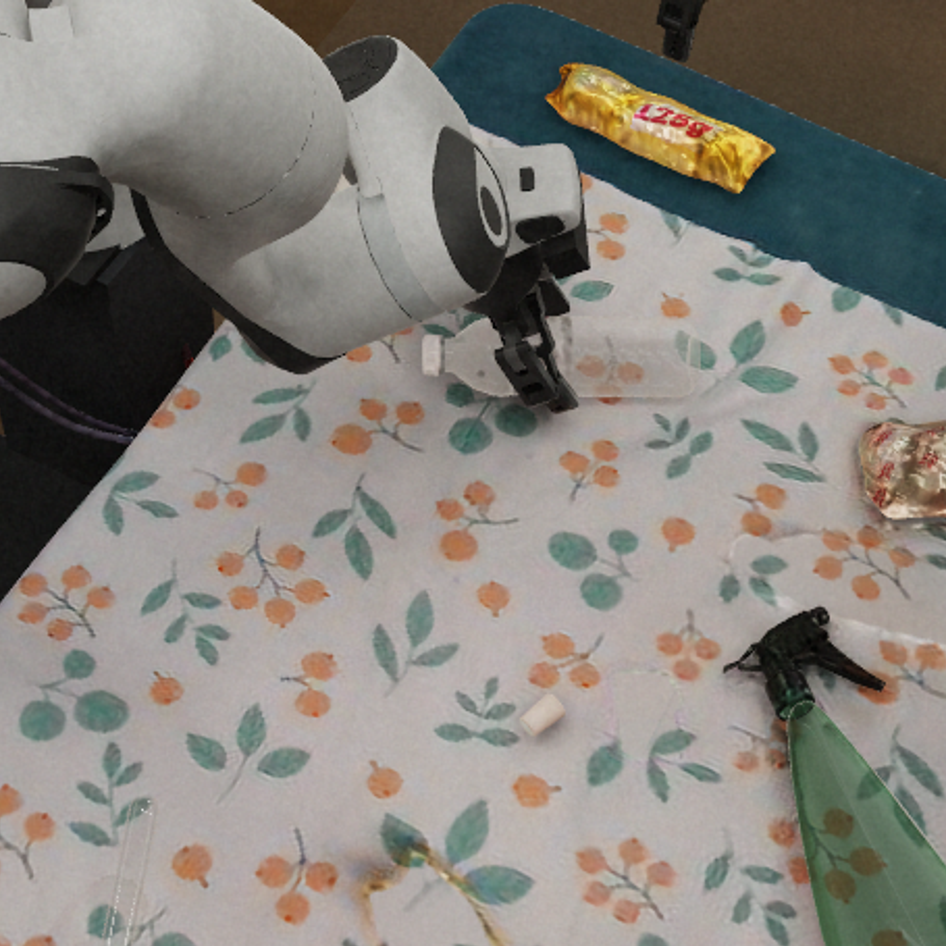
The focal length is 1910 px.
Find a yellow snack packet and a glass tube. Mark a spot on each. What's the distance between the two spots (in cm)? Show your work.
Yellow snack packet: pixel (672, 123), depth ≈ 162.7 cm
Glass tube: pixel (134, 845), depth ≈ 121.4 cm
Difference in the image plane ≈ 64.5 cm
Depth difference = 162.7 - 121.4 = 41.3 cm
Straight-line distance = √(difference in the image plane² + depth difference²) = √(64.5² + 41.3²) = 76.6 cm
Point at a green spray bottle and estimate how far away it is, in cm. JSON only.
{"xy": [878, 888], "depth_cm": 120.1}
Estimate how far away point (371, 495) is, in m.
1.411
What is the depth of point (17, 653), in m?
1.302
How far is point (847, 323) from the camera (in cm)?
156.5
